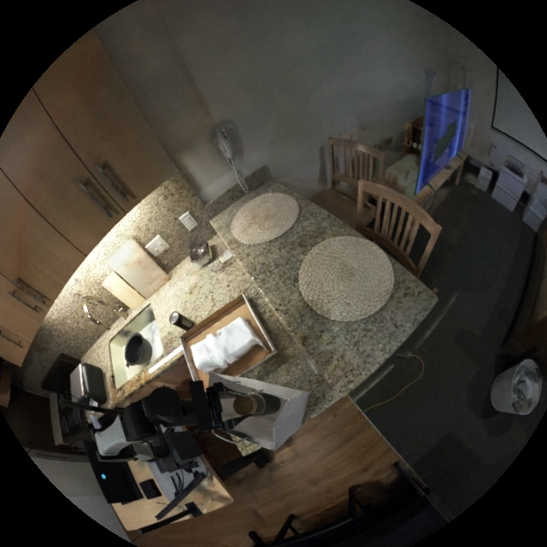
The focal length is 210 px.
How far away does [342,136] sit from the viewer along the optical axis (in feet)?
4.41

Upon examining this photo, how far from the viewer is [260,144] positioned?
110.4 cm

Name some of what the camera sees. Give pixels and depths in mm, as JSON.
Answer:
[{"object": "cutting board", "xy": [144, 270], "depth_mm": 1136}, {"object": "wooden board", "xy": [114, 288], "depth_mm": 1088}, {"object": "round placemat", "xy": [354, 262], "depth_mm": 786}, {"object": "cabinet door", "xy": [62, 177], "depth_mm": 418}, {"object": "white cloth", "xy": [236, 342], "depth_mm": 845}]

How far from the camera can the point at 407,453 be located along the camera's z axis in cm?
89.5

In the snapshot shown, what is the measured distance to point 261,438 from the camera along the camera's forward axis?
0.42 metres

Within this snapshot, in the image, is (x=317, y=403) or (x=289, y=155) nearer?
(x=317, y=403)

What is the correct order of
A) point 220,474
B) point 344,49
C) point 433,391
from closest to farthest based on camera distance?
point 220,474 < point 344,49 < point 433,391

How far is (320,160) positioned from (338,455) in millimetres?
2210

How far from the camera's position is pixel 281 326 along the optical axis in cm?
87.5

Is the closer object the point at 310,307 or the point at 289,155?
the point at 310,307

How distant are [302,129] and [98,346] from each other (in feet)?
7.24

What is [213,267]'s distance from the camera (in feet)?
3.89

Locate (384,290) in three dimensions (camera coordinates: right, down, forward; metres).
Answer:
(0.401, 0.060, 0.688)

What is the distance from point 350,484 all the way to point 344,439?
403 millimetres

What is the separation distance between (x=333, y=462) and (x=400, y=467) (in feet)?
1.66

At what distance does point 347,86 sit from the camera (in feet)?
3.42

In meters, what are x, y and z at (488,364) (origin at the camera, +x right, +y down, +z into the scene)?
(1.759, 0.745, 0.948)

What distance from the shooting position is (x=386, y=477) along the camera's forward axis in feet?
2.75
